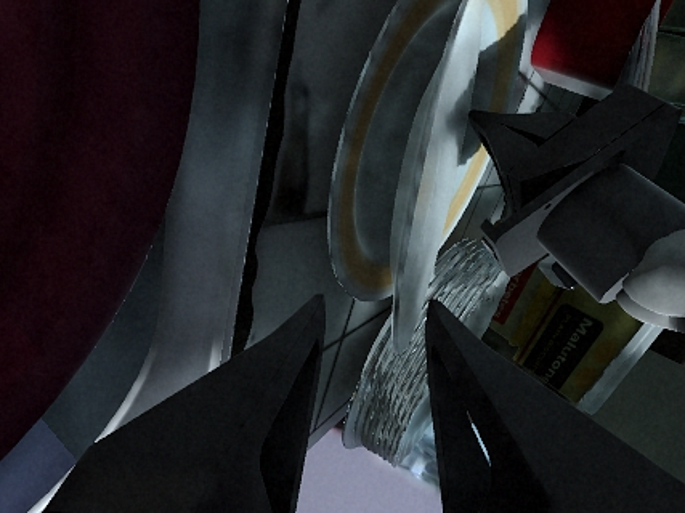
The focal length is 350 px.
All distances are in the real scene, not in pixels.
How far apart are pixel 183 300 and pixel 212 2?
0.09 m

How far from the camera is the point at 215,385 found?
2.47 inches

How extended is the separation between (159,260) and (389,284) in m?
0.15

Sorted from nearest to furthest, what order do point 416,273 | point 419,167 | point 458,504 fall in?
1. point 458,504
2. point 419,167
3. point 416,273

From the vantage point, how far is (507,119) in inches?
8.12

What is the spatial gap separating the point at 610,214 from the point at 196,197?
0.573ft

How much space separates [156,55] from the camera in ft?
0.28

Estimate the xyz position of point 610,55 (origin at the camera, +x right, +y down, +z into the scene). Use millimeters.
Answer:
(204, -153, 256)

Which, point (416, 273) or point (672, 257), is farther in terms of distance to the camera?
point (416, 273)

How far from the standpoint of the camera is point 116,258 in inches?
3.90

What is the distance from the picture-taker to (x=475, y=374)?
0.218 ft

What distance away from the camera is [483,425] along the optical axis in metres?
0.06

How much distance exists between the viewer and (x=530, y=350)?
53.1 centimetres

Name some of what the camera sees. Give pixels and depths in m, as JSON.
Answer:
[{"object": "white plate", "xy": [435, 105], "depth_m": 0.102}]

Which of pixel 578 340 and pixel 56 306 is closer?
pixel 56 306

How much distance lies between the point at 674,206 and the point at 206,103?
0.19 m

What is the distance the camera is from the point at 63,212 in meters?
0.10

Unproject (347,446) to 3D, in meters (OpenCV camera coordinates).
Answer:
(0.006, 0.183, 0.335)
